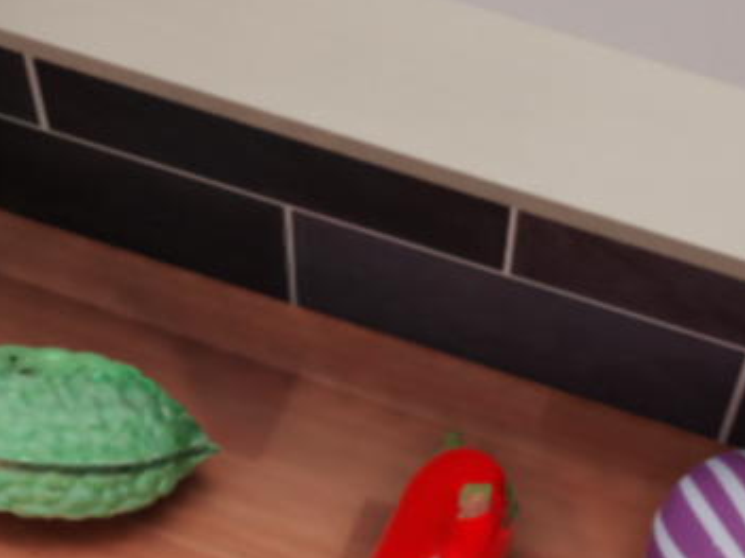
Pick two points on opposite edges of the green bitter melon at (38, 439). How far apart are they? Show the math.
Physical span ≈ 4.3 cm
Opposite edges: (34, 517), (44, 348)
Span in pixels = sqrt((44 - 34)^2 + (517 - 348)^2) = 169 px
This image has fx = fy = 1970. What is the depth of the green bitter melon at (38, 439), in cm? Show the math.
Depth = focal length * physical span / span in pixels = 1970 * 4.3 / 169 = 50.1 cm
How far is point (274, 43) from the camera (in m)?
0.43
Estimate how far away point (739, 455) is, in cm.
48.1
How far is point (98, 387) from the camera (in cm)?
49.0
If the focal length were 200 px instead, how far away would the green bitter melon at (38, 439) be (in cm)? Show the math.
Depth = focal length * physical span / span in pixels = 200 * 4.3 / 169 = 5.1 cm
